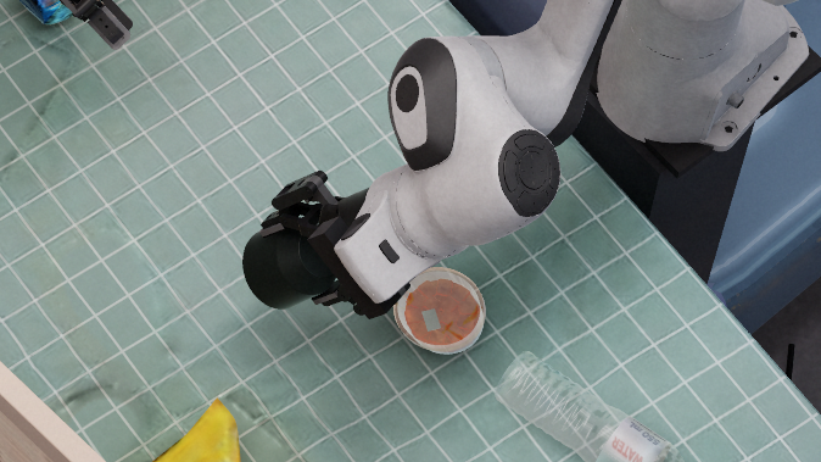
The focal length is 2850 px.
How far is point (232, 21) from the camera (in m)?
2.901
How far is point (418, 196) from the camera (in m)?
2.409
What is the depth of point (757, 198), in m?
3.348
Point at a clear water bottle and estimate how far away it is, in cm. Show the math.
Pixel: (545, 407)
Opposite edges: (581, 457), (614, 407)
Size in the image = sqrt((614 - 581)^2 + (457 - 407)^2) = 60 px
Actual size ≈ 5.7 cm
Depth = focal length * actual size / size in the image = 2850 * 5.7 / 60 = 270.8 cm
